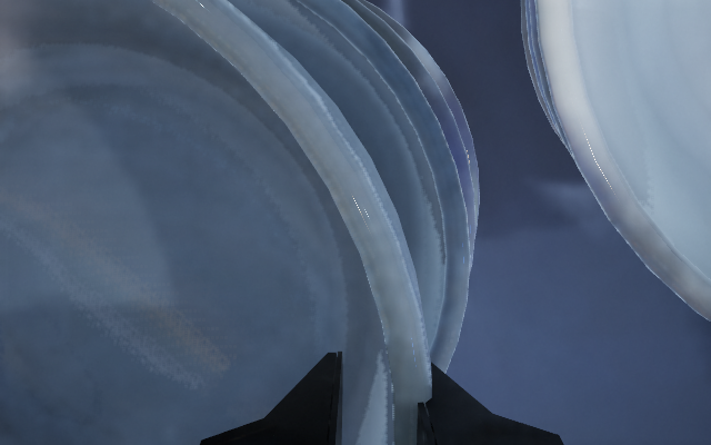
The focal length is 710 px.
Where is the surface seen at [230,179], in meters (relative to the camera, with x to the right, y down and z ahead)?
(-0.022, -0.007, 0.122)

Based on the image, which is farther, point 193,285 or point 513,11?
point 513,11

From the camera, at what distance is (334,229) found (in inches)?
4.47

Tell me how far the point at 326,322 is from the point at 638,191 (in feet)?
0.180

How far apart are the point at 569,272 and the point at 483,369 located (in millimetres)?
45

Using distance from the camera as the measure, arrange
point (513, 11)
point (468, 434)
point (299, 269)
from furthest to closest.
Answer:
point (513, 11) → point (299, 269) → point (468, 434)

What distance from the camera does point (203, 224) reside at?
12.6cm

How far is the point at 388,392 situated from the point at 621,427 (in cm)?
17.1

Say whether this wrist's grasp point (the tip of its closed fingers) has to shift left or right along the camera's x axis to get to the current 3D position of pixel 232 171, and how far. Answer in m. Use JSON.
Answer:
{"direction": "left", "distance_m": 0.023}

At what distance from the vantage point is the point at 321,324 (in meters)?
0.122

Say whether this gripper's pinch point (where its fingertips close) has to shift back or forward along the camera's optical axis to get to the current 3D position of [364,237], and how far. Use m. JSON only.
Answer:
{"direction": "back", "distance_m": 0.031}

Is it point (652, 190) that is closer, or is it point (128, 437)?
point (652, 190)

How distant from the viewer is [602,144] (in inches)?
3.42

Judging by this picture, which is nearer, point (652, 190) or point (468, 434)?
point (468, 434)

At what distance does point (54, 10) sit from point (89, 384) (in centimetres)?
7.2

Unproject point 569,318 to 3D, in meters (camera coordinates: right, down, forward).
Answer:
(0.070, 0.032, 0.232)

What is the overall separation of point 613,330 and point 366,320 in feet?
0.476

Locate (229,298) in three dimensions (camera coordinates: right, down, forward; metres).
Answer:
(-0.023, 0.014, 0.129)

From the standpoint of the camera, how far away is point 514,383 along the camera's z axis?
241 mm

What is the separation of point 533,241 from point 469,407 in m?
0.165

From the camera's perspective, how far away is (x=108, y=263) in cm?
13.3

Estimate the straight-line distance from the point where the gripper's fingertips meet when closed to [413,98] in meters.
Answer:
0.044

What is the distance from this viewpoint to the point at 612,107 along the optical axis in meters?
0.105

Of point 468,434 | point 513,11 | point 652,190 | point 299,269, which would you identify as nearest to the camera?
point 468,434

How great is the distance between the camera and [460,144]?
0.145 metres

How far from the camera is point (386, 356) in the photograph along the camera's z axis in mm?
100

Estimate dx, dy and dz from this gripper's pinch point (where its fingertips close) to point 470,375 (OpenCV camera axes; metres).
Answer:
(0.037, 0.033, 0.143)
